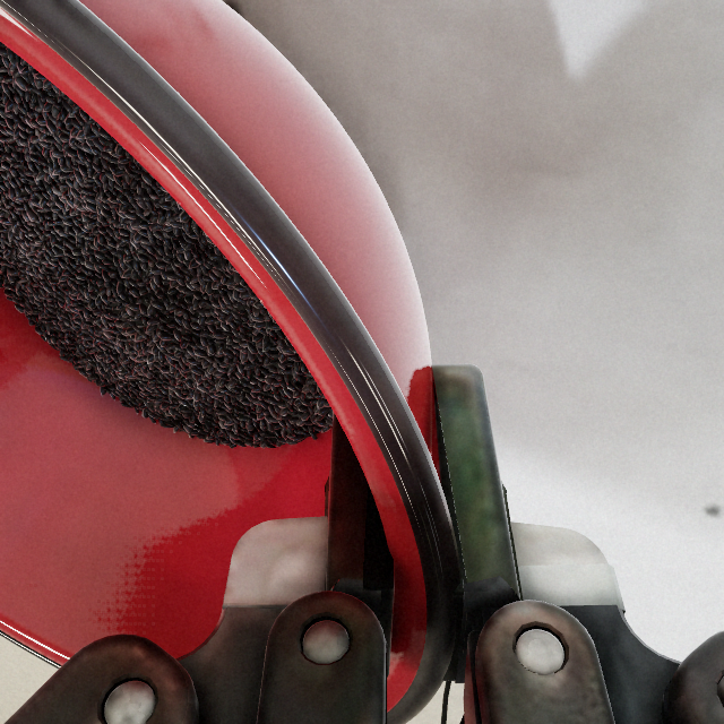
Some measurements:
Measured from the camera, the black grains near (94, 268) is 16.2 cm away.
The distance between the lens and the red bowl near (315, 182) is 8.9 cm.
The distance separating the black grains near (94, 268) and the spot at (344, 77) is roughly 6.3 cm.
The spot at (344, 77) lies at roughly 13.4 cm from the camera.
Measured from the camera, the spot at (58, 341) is 18.4 cm away.
